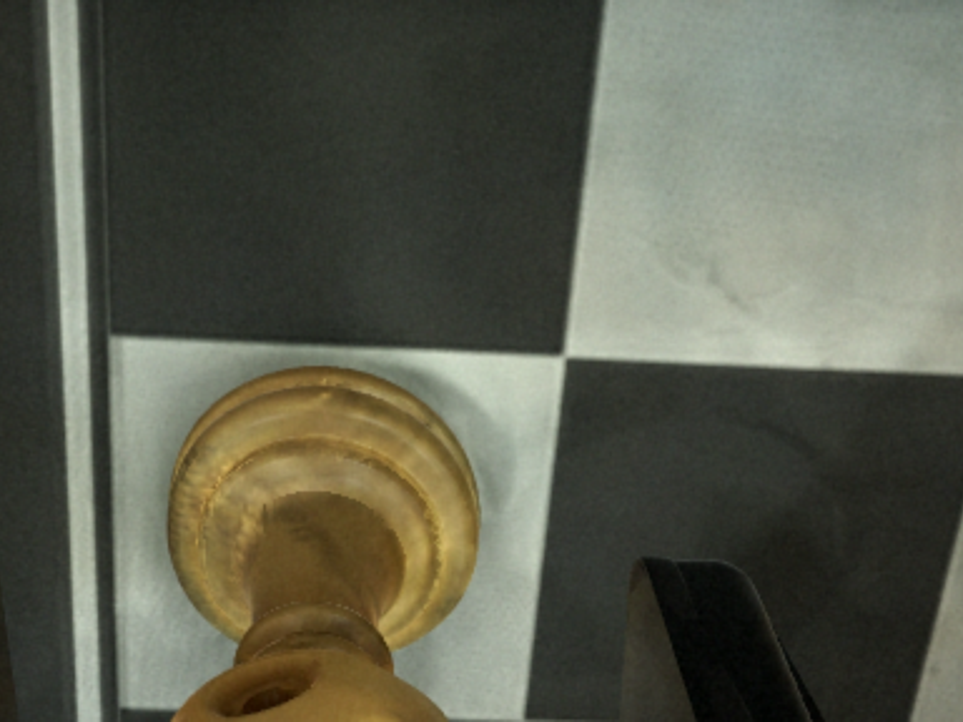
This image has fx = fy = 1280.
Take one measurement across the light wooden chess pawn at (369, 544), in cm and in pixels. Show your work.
Real size ≈ 2.7 cm
Endpoints: (168, 544), (478, 544)
Size in pixels = 478 - 168 = 310 px
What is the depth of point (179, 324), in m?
0.113
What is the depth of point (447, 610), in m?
0.115
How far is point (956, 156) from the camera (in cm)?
10.8
